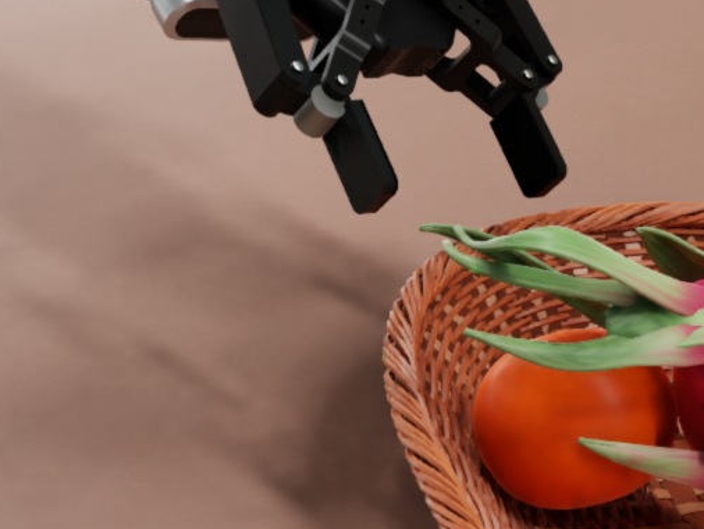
(1) distance camera the spot at <327, 305>
Measure in centimeters.
Solution: 79.6 centimetres
(2) Looking at this photo, is the spot at <163, 209> or the spot at <651, 61> farther from where the picture was taken?
Solution: the spot at <651, 61>
(3) Would you say the spot at <497, 506> or the spot at <160, 170> is farther from the camera?
Solution: the spot at <160, 170>
(4) What is the distance between the camera and the spot at <194, 394>, in centimeters?
Solution: 73.0 centimetres
